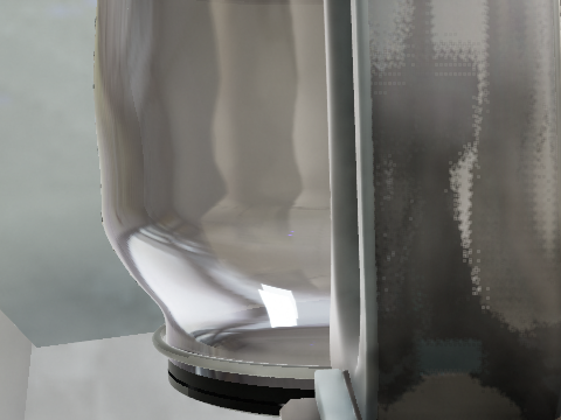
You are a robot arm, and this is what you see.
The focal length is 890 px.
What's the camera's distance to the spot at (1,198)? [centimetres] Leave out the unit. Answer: 47.3
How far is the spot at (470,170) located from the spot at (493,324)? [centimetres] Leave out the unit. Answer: 2.3
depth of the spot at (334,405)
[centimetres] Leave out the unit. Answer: 14.7
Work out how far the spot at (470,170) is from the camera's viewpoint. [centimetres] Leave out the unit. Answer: 12.7
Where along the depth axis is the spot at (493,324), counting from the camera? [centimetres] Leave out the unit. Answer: 12.9
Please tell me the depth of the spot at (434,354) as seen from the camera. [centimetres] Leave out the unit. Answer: 13.0
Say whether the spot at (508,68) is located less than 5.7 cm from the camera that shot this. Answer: no
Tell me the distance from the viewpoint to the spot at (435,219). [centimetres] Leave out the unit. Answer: 12.8
